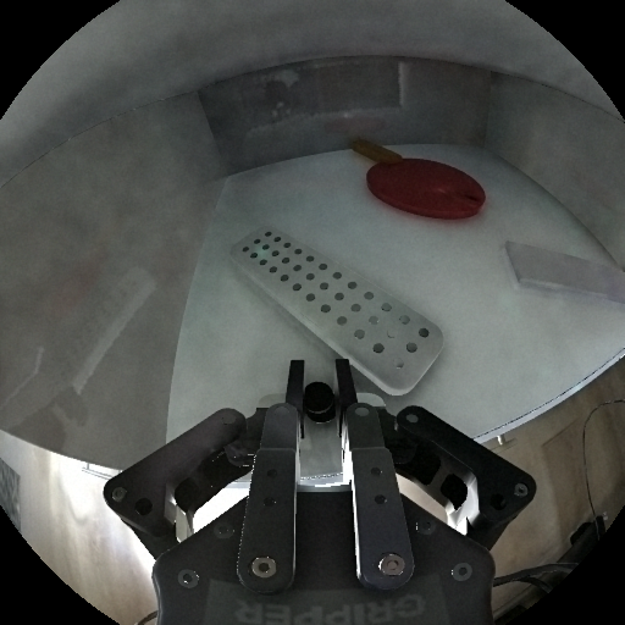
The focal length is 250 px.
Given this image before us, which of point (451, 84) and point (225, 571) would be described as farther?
point (451, 84)

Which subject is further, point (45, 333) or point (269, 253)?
point (269, 253)

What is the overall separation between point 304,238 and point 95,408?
214 millimetres

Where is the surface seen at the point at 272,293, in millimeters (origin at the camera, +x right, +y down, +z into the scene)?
(-29, -14, 180)

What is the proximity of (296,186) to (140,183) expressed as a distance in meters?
0.205

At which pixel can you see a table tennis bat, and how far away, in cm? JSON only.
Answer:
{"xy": [414, 178], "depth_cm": 26.0}

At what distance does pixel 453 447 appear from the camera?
0.212 feet

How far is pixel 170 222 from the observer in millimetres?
197

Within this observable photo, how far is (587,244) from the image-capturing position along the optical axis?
17.2 centimetres

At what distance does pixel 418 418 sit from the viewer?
8.0 cm

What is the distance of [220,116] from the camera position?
299mm

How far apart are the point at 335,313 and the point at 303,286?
32 millimetres

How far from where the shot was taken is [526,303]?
0.151 metres

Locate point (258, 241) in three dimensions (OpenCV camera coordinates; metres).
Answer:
(-0.047, -0.062, 0.210)

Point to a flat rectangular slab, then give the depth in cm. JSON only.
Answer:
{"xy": [523, 255], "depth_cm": 16.8}

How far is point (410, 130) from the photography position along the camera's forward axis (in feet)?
1.132

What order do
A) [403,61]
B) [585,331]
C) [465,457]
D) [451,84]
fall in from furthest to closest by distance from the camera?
[451,84], [403,61], [585,331], [465,457]

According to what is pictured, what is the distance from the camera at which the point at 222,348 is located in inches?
6.92

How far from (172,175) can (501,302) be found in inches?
12.53
